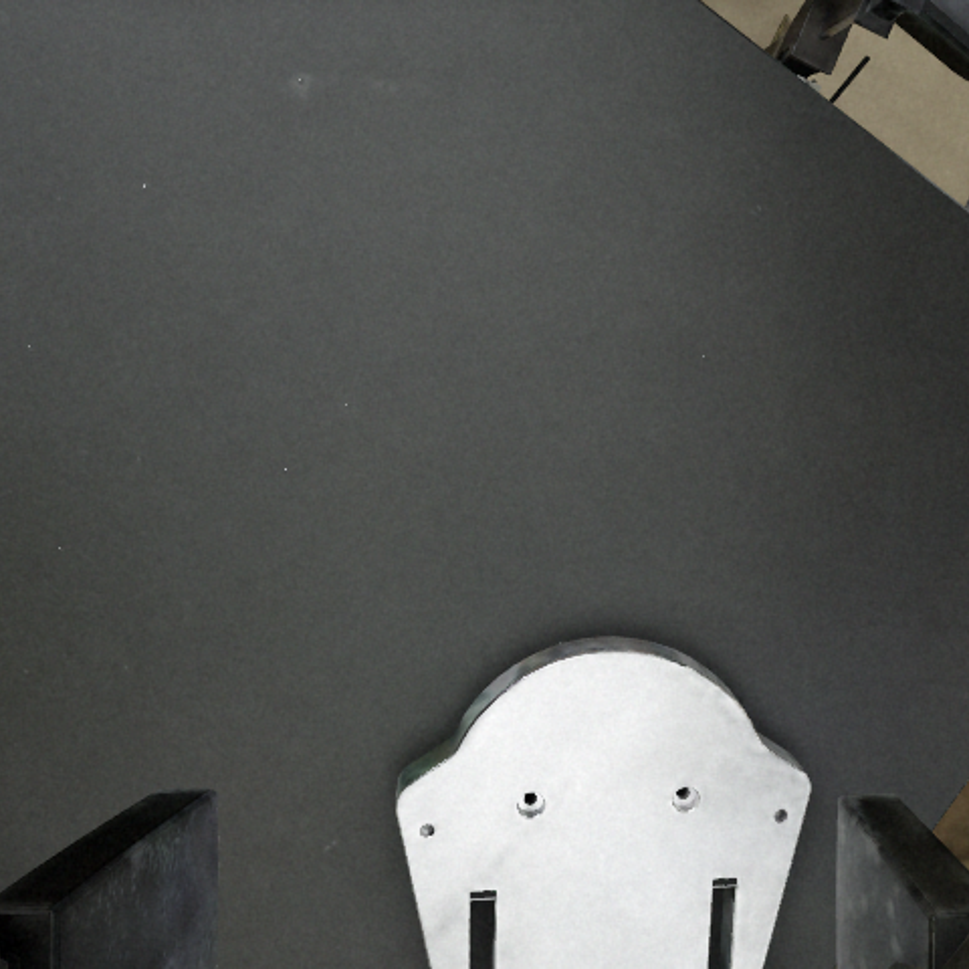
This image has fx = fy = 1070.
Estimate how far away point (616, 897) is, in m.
0.491
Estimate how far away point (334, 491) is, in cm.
45.6
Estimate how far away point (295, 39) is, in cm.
41.9
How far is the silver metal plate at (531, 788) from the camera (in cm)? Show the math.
True span ≈ 18.7 cm
Edge pixels: (395, 802), (806, 802)
Span in the image = 806 - 395 = 411 px
Distance from the camera = focal length * true span / span in the image = 1070 * 18.7 / 411 = 48.7 cm
